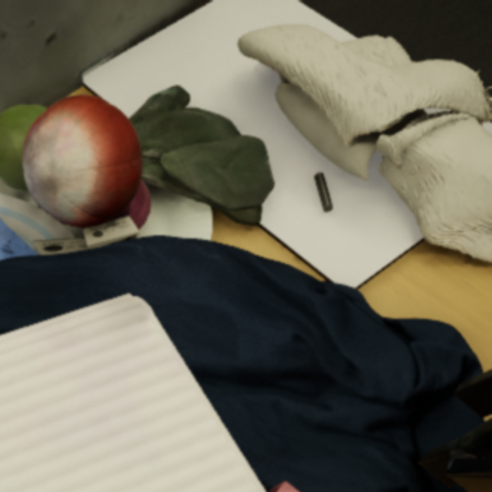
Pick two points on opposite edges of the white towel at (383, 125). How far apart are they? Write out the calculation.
Actual size ≈ 10.1 cm
Edge pixels: (346, 172), (439, 59)
Apparent size = √((439 - 346)² + (172 - 59)²) = 146 px
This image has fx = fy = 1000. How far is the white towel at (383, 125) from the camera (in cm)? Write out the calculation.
Distance = focal length · actual size / apparent size = 1000 · 10.1 / 146 = 69.2 cm
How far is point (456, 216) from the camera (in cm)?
67.8
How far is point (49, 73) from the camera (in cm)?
78.9
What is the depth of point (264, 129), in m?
0.772
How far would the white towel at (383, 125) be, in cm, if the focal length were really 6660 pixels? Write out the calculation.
Distance = focal length · actual size / apparent size = 6660 · 10.1 / 146 = 460.7 cm
